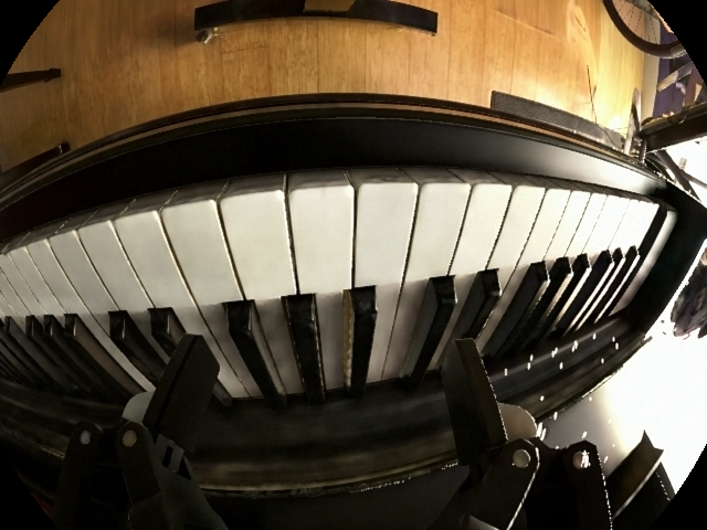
Q1. Where along the depth axis is the surface at x=330, y=23, counting from the camera (millimeters)?
A1. 551 mm

Q2. What's the distance to the surface at x=440, y=473 from the camera position (millimeters)?
A2. 130 mm

Q3. Which sits closer to the camera, the surface at x=602, y=372 or the surface at x=609, y=182, in this frame?
A3. the surface at x=609, y=182

Q4. Which one is more in the foreground, the surface at x=516, y=62 or the surface at x=151, y=189?
A4. the surface at x=151, y=189

Q5. How far off is the surface at x=441, y=490 from whoever took this picture (millimeters)?
A5. 128 mm

